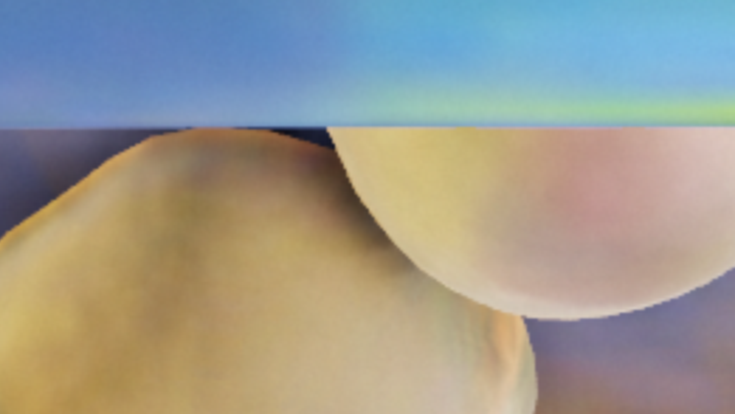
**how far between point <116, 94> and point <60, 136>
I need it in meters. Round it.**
Looks like 0.07 m.

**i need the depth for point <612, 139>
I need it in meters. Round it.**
0.13 m.

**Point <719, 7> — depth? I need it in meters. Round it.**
Approximately 0.09 m.

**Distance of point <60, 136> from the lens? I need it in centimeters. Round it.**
Approximately 17 cm.

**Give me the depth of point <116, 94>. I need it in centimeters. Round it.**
Around 10 cm.

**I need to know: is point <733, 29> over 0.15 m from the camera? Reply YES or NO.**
NO

